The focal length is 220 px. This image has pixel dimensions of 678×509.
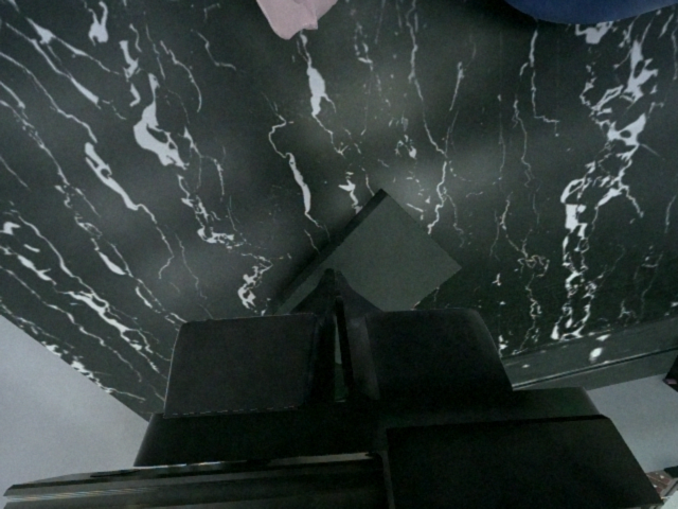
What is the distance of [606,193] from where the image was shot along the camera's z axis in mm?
197

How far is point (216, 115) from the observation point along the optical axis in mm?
159

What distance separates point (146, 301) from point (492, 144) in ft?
1.149

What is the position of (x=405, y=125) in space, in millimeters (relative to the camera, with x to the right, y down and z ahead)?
(50, -97, 166)

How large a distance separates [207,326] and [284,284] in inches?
7.69

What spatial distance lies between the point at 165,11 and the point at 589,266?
411 millimetres

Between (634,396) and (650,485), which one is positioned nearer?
(650,485)

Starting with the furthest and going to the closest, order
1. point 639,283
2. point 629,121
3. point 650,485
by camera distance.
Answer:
1. point 639,283
2. point 629,121
3. point 650,485

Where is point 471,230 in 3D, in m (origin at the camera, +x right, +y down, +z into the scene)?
(0.124, -0.022, 0.207)

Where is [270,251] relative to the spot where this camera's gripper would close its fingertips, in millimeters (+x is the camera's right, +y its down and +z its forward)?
(-61, -12, 65)

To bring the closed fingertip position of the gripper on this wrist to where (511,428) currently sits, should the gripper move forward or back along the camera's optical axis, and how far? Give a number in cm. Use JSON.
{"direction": "back", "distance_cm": 11.5}

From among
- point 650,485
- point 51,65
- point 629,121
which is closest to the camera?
point 650,485

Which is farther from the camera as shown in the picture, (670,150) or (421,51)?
(670,150)

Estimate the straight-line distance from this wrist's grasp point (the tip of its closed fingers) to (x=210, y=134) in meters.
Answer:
0.136

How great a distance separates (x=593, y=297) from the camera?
0.250m

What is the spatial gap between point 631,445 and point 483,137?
679mm

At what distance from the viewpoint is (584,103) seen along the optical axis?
0.165m

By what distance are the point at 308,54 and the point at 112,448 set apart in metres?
0.549

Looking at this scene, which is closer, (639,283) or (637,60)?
(637,60)

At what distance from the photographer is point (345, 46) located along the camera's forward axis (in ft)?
0.475

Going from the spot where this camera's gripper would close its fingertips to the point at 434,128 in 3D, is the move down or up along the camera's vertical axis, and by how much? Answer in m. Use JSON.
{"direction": "up", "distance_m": 0.105}

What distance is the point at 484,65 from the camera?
152mm

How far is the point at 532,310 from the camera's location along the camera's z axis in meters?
0.255

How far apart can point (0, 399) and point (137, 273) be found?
9.44 inches

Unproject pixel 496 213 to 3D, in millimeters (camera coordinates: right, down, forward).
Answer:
(143, -37, 201)

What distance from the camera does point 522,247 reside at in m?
0.218

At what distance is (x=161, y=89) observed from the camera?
0.151m
